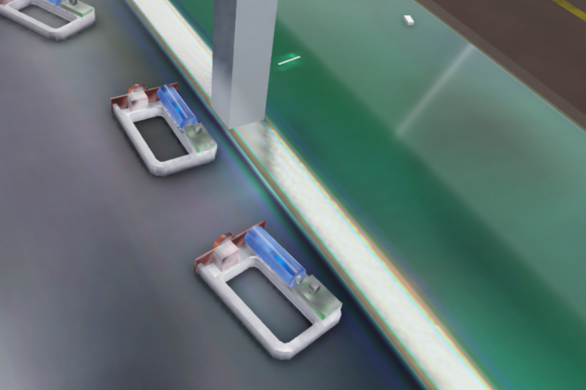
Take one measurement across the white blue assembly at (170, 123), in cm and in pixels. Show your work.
True span ≈ 6.1 cm
Edges: (134, 147), (191, 111)
Span in pixels = √((191 - 134)² + (147 - 111)²) = 67 px
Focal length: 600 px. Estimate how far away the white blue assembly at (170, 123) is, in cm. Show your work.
Depth = focal length × true span / span in pixels = 600 × 6.1 / 67 = 54.6 cm
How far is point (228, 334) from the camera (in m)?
0.413
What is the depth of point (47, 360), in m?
0.384
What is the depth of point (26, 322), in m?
0.400
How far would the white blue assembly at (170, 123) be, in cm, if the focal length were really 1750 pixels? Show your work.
Depth = focal length × true span / span in pixels = 1750 × 6.1 / 67 = 159.3 cm
